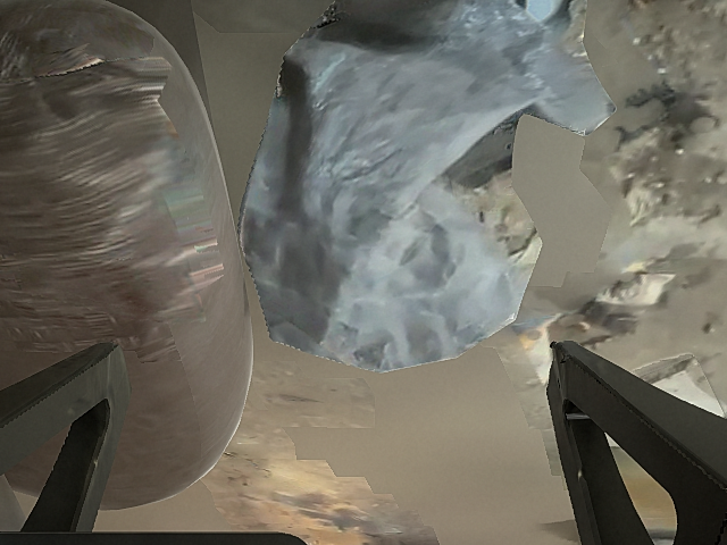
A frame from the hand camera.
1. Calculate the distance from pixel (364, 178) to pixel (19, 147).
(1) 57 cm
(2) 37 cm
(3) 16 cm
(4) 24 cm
(4) 24 cm
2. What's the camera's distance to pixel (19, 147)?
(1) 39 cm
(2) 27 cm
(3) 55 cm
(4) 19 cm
(1) 39 cm
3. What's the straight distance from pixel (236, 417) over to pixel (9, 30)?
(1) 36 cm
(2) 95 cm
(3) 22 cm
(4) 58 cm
(1) 36 cm
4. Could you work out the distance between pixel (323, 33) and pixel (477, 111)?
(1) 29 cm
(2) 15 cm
(2) 15 cm
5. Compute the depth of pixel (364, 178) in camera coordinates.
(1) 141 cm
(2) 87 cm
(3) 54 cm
(3) 54 cm
